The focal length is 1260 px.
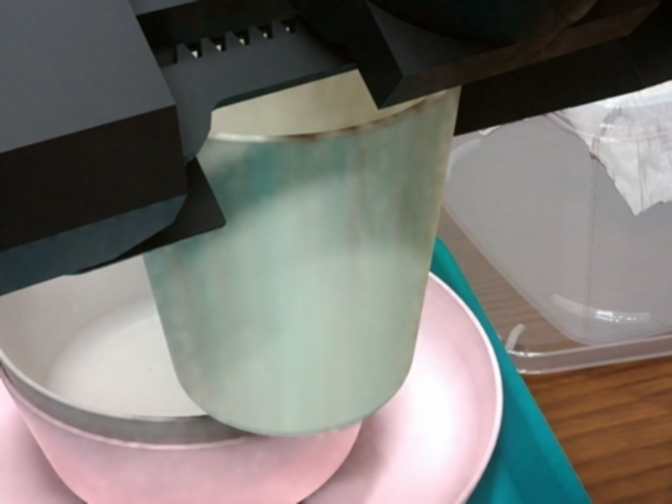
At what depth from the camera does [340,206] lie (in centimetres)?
24.0

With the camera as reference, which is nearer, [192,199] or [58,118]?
[58,118]

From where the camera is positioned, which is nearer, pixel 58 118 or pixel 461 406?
pixel 58 118

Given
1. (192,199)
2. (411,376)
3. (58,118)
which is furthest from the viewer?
(411,376)

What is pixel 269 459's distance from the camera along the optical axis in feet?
1.111

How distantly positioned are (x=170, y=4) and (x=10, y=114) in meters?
0.032

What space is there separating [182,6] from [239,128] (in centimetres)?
12.6

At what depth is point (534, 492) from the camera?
374mm

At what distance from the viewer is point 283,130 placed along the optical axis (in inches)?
12.04

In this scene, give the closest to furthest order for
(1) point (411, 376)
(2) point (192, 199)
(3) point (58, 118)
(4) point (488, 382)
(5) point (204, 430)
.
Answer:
(3) point (58, 118) → (2) point (192, 199) → (5) point (204, 430) → (4) point (488, 382) → (1) point (411, 376)

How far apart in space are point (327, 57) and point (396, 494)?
214mm

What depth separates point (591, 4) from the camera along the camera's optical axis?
0.603ft

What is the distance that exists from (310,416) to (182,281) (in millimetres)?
44

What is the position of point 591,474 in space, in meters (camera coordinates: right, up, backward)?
(0.080, -0.070, -0.394)

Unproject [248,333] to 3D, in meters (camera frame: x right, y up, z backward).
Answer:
(-0.018, -0.017, -0.260)

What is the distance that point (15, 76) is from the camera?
15.8 centimetres

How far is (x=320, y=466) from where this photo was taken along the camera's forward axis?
360 mm

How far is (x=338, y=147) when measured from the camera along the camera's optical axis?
0.756ft

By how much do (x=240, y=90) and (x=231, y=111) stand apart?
119 millimetres

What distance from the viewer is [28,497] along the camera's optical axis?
1.239 ft

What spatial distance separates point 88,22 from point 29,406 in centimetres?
19.6

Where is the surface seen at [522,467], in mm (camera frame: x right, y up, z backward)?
(57, -65, -382)
